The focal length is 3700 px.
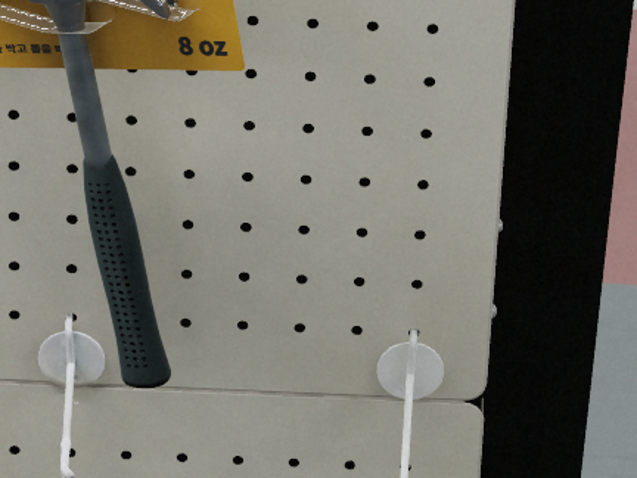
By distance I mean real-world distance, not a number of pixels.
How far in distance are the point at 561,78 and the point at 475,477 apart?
214 millimetres

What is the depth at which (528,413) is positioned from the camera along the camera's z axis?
1.978 meters

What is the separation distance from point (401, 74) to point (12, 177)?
202mm

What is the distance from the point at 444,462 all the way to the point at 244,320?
0.437ft

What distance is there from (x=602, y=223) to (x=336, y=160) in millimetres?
168

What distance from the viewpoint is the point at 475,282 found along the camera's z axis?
186.3 centimetres

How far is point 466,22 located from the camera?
178.8 centimetres

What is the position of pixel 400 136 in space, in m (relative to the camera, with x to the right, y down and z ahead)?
(0.040, -0.050, 1.820)

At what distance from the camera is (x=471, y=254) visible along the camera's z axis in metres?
1.855

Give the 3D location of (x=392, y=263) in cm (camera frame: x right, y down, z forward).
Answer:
(3.7, 1.2, 185.8)

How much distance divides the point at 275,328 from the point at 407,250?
8.2cm

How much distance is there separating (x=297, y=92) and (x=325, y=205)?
0.066 metres

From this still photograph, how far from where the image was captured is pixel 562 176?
6.252ft

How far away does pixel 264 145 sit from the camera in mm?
1825

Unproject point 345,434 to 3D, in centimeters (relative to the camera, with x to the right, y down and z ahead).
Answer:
(1.4, 10.1, 191.0)

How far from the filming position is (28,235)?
6.085ft

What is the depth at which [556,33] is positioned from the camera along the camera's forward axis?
1.861m

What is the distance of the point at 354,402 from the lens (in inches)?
74.81
